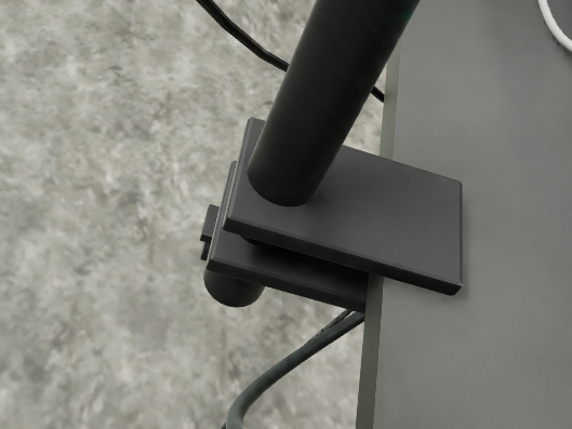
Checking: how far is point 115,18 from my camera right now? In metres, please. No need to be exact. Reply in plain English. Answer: That's 1.8 m.
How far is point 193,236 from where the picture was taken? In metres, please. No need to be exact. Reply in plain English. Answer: 1.5 m.
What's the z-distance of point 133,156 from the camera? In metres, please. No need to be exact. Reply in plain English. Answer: Roughly 1.6 m.
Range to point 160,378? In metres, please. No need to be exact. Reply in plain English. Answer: It's roughly 1.3 m from the lens.
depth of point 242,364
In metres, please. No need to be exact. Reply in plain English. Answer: 1.4 m or so.
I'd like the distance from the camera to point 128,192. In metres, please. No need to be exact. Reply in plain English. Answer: Point 128,192 sits about 1.5 m away.
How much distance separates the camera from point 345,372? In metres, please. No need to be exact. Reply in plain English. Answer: It's about 1.5 m away.
